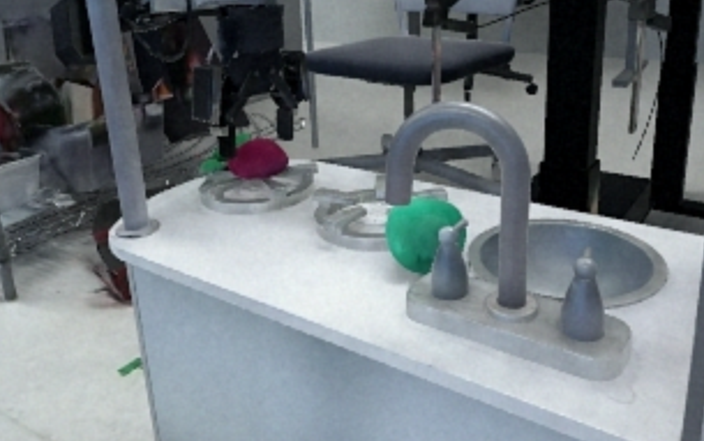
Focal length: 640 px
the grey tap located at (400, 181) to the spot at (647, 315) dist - 21 centimetres.
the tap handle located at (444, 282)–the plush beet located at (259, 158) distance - 31 centimetres.
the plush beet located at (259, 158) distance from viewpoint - 71 centimetres.
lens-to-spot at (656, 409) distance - 39 centimetres.
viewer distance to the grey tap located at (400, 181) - 45 centimetres.
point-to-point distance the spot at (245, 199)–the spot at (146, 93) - 138 centimetres.
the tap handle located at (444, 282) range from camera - 48 centimetres.
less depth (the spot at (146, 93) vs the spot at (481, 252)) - The spot at (481, 252).
